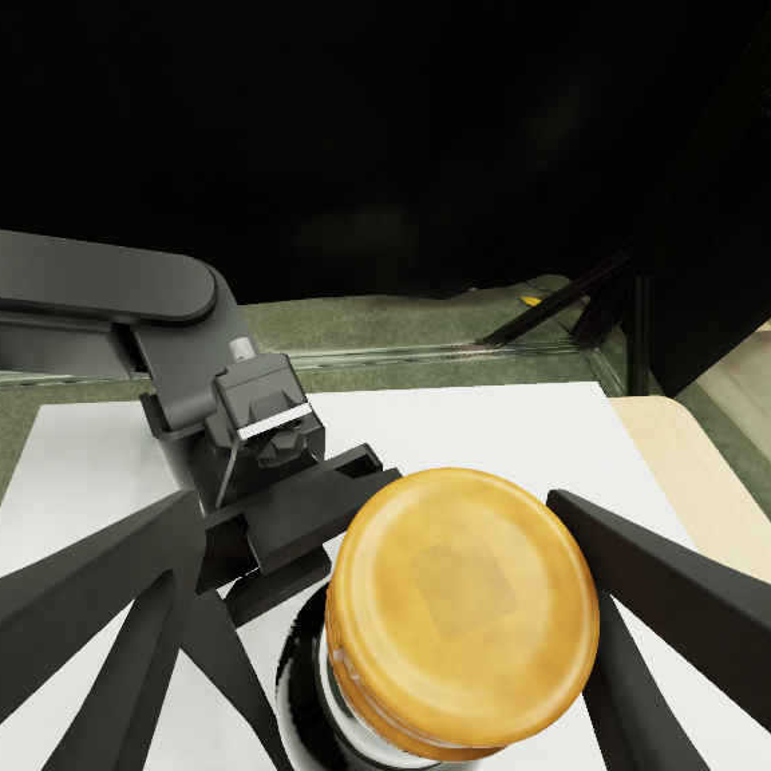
The point at (276, 544) — how far ahead of the fingertips along the approach axis in millimetres?
66 mm
how far to the point at (186, 458) from the fingertips
Report lengths in millimetres.
164 mm
How far ahead of the fingertips, along the approach axis, is the point at (28, 329) in millimetres?
147 mm
In the wrist camera image, what side-to-side and up-down translation aligns the tool tip with the point at (276, 544) in millimetres?
left: 37 mm, down: 71 mm
